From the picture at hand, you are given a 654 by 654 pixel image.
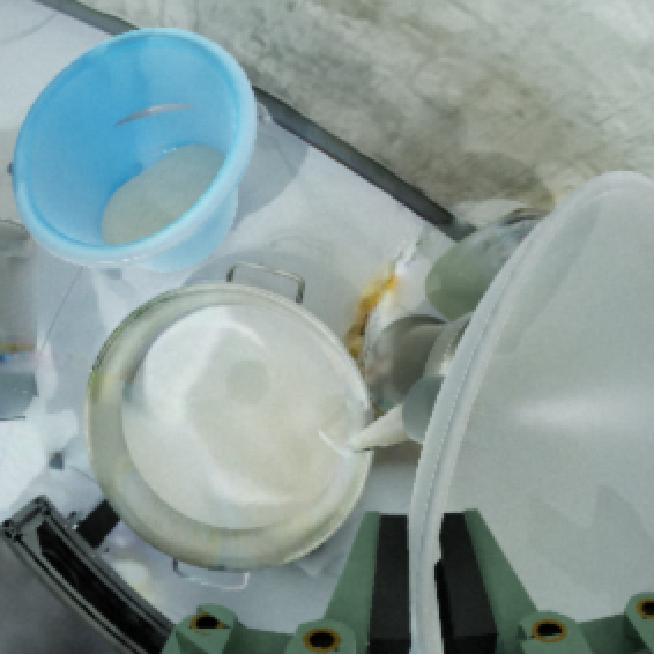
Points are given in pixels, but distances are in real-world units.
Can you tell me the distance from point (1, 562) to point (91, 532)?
0.774 feet

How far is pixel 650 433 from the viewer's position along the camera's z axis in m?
0.194

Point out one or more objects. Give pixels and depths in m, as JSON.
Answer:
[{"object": "steel pot", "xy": [100, 449], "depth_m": 0.538}, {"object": "blue plastic container", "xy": [160, 202], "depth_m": 0.654}]

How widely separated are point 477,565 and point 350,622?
3.3 centimetres

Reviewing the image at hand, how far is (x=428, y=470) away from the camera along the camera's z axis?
0.089 metres

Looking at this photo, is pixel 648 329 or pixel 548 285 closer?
pixel 548 285

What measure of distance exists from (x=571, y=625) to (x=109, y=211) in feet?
2.657

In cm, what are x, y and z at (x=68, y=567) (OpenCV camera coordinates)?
(-39.0, 33.4, 46.1)

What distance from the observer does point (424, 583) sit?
7.9cm

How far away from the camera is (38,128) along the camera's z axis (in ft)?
1.420

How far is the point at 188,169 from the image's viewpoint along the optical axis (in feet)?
2.262

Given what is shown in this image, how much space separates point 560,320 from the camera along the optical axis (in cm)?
18.9

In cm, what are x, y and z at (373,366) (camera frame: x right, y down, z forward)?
(8.2, 7.0, 74.7)

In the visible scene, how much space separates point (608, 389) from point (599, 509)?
0.245 feet

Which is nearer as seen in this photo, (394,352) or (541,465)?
(541,465)

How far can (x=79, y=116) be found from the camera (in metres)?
0.506

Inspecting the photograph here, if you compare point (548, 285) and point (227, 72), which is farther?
point (227, 72)

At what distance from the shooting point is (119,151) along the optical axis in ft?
2.155
